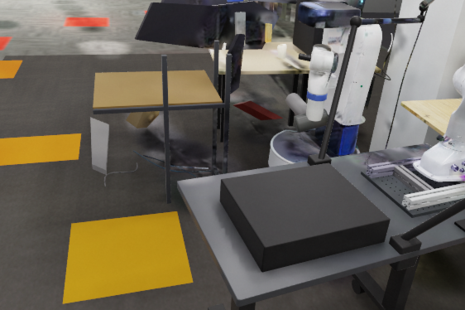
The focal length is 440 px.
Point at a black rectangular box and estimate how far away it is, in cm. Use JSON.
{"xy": [299, 231], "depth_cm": 124.4}
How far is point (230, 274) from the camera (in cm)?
119.6
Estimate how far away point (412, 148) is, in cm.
200.5
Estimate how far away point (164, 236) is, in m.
2.542
